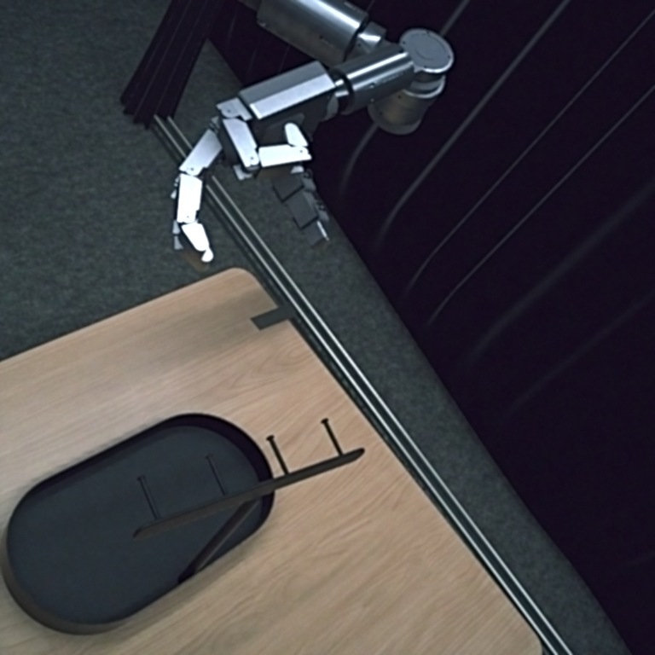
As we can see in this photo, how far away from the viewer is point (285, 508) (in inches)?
39.91

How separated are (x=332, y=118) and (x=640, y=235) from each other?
33.41 inches

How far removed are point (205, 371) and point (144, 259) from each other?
0.99 meters

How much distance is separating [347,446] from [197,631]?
30.5 cm

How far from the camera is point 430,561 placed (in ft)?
3.51

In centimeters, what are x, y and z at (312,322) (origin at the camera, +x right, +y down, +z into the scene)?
(-3.4, -1.1, 208.9)

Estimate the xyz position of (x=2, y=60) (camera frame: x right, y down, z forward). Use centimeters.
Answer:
(-75.3, -61.8, 213.8)

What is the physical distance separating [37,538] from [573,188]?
48.78 inches

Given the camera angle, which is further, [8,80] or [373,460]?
[8,80]

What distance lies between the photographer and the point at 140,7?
8.217 ft

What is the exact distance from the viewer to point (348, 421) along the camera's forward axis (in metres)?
1.13

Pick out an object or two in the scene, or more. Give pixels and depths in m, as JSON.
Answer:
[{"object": "grey tape strip", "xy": [281, 316], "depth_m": 1.174}, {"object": "black peg stand", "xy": [117, 565], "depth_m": 0.882}]

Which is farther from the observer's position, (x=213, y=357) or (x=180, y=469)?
(x=213, y=357)

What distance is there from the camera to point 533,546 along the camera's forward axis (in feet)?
6.85

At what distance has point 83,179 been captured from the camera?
2.05 meters

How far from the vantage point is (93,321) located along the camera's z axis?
6.066ft

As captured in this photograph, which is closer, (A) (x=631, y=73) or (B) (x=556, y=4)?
(A) (x=631, y=73)

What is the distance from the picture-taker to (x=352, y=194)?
221.3 centimetres
